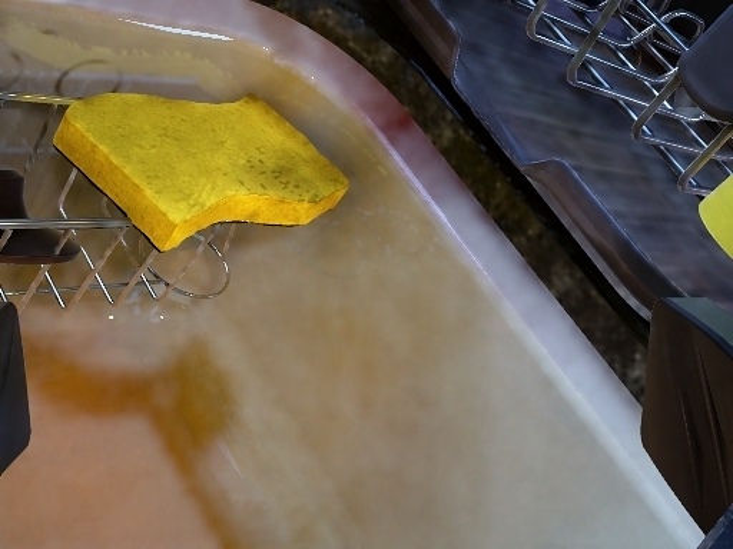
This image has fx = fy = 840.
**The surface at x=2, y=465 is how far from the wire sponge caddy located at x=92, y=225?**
Around 21.0 centimetres

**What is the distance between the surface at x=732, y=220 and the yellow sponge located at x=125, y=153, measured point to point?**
Around 22.3 centimetres

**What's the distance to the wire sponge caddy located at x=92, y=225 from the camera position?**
Around 30.8 centimetres

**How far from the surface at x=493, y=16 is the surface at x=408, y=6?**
Around 12.8 centimetres

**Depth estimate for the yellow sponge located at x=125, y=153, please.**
Around 32.2 centimetres

